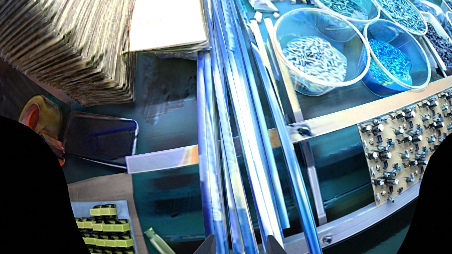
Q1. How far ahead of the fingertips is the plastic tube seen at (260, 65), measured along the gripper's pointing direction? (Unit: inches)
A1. 6.9 in

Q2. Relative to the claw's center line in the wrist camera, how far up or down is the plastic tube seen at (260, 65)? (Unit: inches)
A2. 4.3 in up

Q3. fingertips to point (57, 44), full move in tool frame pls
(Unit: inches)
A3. 7.0 in left / 5.4 in up / 1.8 in forward

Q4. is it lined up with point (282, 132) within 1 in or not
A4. no

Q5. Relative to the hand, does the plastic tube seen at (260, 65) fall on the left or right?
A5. right

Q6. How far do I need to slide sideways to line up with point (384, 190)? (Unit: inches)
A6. 6.9 in right

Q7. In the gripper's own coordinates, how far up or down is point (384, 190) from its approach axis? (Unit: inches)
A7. 1.4 in down

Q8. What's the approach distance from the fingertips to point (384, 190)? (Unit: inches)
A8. 3.2 in

